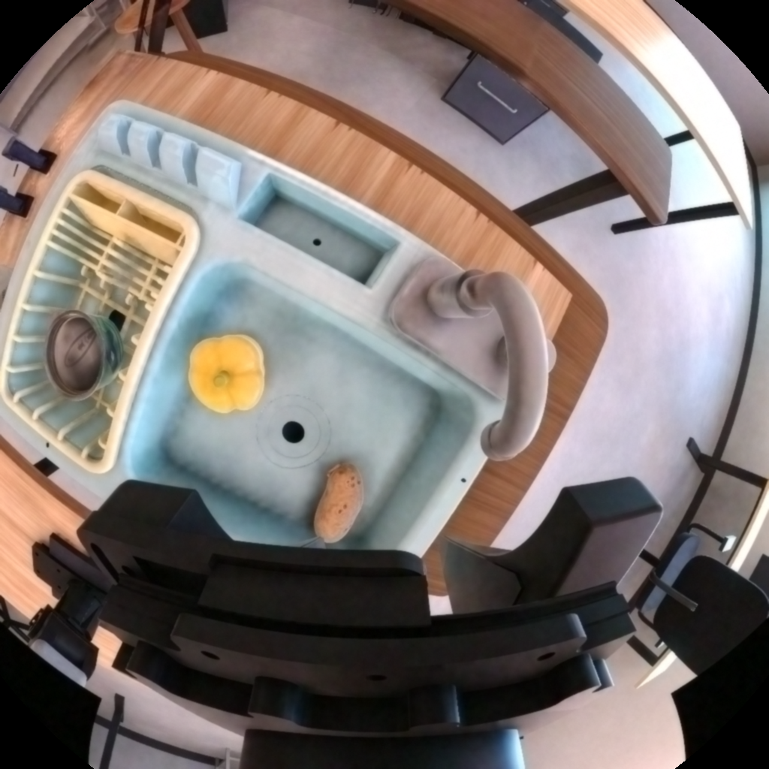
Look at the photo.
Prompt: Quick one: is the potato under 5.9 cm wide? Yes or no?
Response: Yes

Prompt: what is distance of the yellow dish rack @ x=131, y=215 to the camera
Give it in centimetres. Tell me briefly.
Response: The camera is 15.5 cm from the yellow dish rack @ x=131, y=215.

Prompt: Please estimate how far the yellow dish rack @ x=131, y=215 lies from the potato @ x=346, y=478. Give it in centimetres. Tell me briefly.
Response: They're about 24.4 cm apart.

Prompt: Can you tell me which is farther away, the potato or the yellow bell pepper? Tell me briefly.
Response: Looks like the potato.

